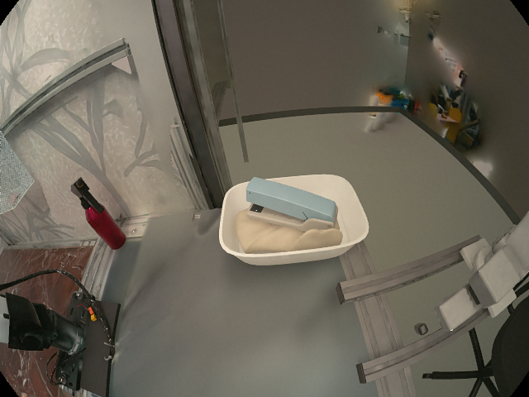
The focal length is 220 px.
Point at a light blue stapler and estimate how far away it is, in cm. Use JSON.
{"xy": [299, 203], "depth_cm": 30.9}
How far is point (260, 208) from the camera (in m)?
0.369
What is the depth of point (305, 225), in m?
0.326
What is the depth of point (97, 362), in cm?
21.1
